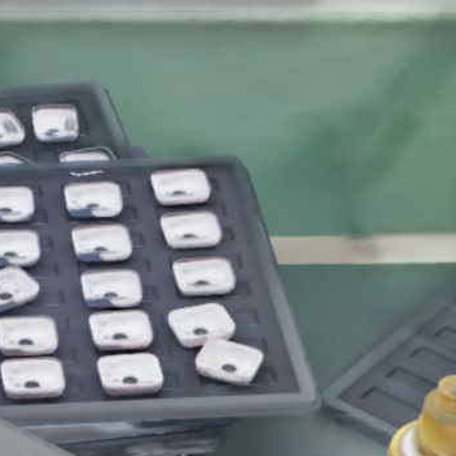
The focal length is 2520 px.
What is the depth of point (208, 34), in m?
2.355
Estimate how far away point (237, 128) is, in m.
2.226
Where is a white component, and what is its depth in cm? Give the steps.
Position in the image: (225, 356)
Endpoints: (198, 353), (257, 369)
Span in the image = sqrt((257 - 198)^2 + (369 - 353)^2) = 61 px
Real span: about 4.4 cm
Depth = focal length * real span / span in the image = 2520 * 4.4 / 61 = 181.8 cm
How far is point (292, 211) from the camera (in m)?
2.126
